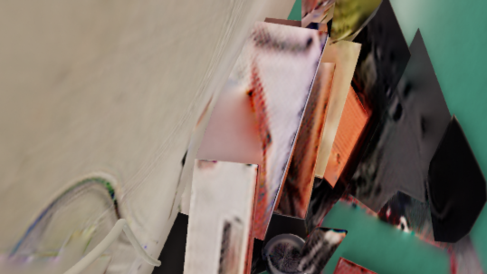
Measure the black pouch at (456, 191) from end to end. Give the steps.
True size ≈ 14.6 cm
Endpoints: (448, 123), (463, 237)
Size in the image = √((463 − 448)² + (237 − 123)²) = 115 px
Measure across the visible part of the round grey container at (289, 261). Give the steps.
True size ≈ 4.7 cm
Endpoints: (262, 259), (300, 257)
Size in the image = √((300 − 262)² + (259 − 257)²) = 38 px
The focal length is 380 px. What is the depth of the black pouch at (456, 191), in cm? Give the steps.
Depth = focal length × true size / size in the image = 380 × 14.6 / 115 = 48.2 cm
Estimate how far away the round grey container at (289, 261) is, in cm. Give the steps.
Depth = focal length × true size / size in the image = 380 × 4.7 / 38 = 47.0 cm
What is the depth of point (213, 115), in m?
0.462
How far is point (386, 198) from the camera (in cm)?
50.2
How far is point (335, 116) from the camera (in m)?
0.486
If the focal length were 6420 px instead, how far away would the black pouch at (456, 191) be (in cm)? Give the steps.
Depth = focal length × true size / size in the image = 6420 × 14.6 / 115 = 815.1 cm
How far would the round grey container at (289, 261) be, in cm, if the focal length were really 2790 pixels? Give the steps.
Depth = focal length × true size / size in the image = 2790 × 4.7 / 38 = 345.1 cm
